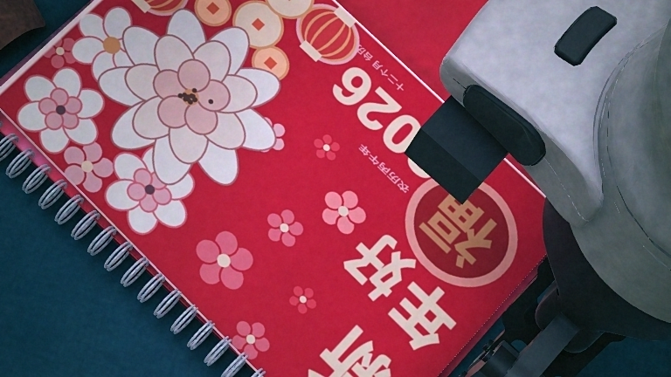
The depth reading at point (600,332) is 61.7 cm.
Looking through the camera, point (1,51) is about 76.4 cm away.
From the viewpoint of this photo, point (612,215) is 53.3 cm away.
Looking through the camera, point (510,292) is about 75.0 cm away.
